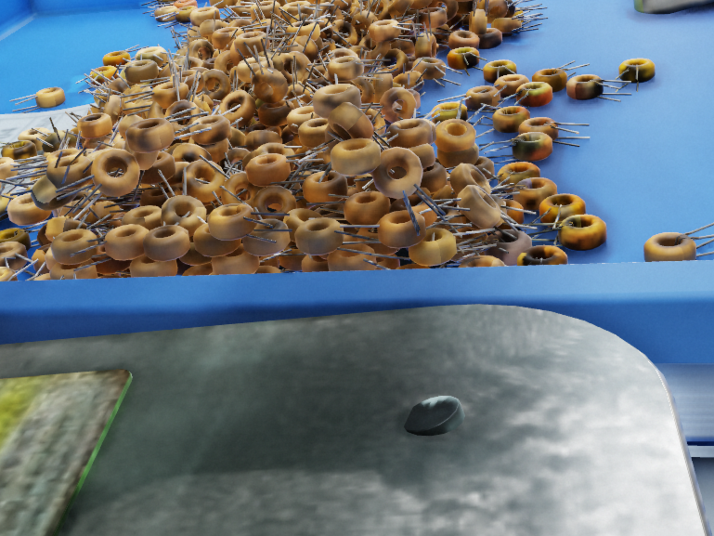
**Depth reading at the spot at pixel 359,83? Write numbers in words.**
Thirty-four centimetres

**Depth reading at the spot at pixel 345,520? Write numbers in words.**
Eleven centimetres

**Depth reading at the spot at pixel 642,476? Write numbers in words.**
Eleven centimetres

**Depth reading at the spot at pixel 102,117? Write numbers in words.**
Thirty-four centimetres

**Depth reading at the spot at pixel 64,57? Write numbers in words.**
Forty-six centimetres

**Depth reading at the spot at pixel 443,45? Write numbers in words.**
Thirty-nine centimetres

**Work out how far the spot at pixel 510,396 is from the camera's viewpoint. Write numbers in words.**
Thirteen centimetres

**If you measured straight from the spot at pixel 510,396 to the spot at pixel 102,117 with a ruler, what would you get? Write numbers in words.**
Twenty-four centimetres

